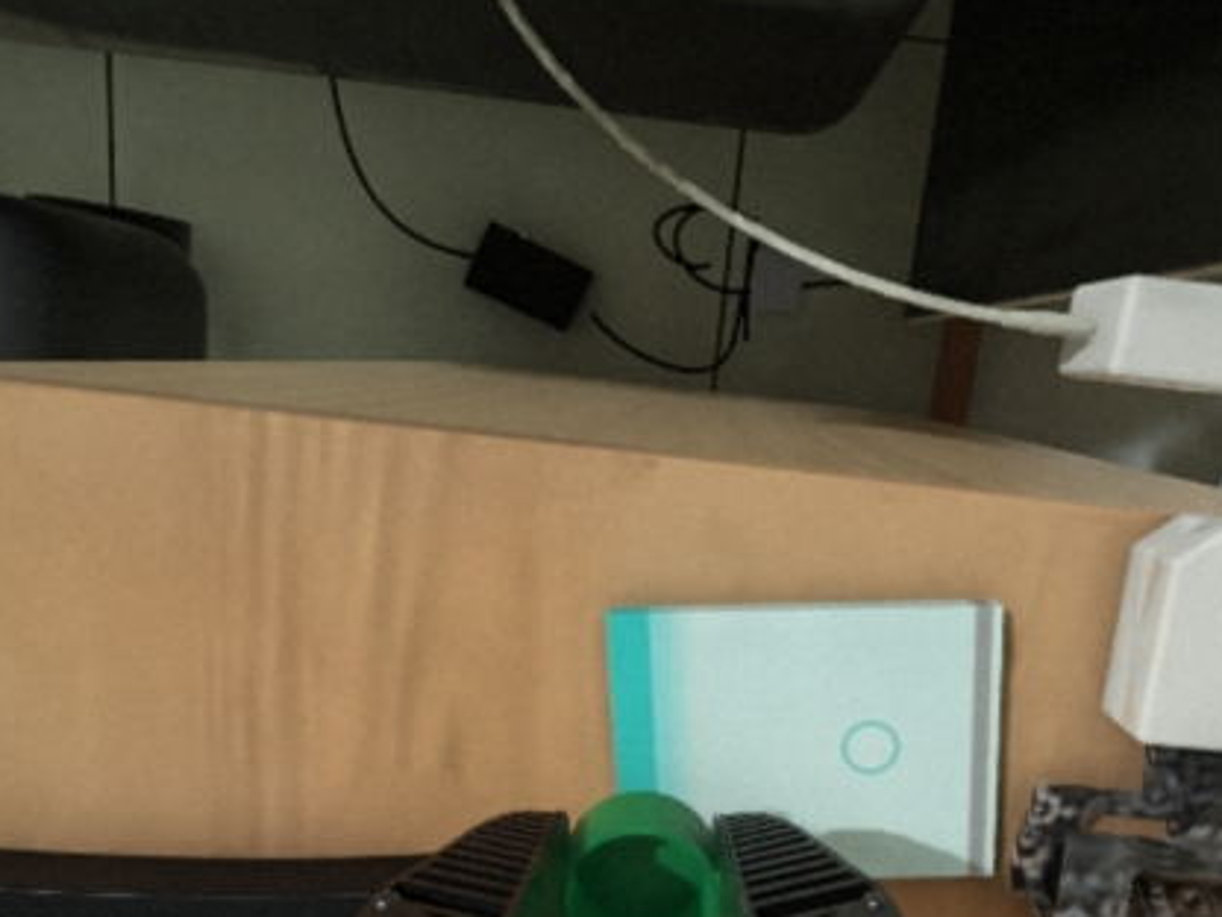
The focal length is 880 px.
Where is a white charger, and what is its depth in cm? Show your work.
Pixel: (1194, 354)
Edge pixels: (1168, 387), (1180, 280)
Span in the image = √((1180 − 1168)² + (387 − 280)²) = 108 px
Real span ≈ 2.9 cm
Distance from the camera = focal length × real span ÷ span in the image = 880 × 2.9 ÷ 108 = 23.6 cm
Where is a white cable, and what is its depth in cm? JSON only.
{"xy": [594, 113], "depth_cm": 29.1}
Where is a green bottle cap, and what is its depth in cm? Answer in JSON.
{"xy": [653, 892], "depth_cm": 17.6}
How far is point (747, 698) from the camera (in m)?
0.203
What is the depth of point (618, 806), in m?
0.167
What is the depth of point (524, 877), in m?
0.140
